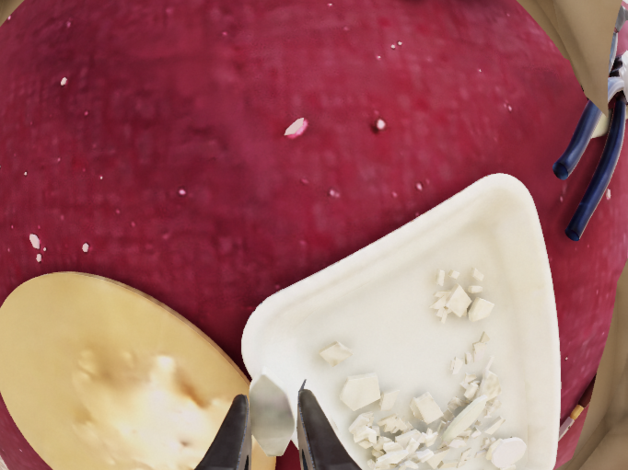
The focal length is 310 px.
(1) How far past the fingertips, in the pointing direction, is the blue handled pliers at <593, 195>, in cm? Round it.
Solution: ~5 cm
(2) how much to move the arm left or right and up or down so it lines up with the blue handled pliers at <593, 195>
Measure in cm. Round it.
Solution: Right by 19 cm and up by 6 cm
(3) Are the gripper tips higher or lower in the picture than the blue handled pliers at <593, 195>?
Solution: Lower
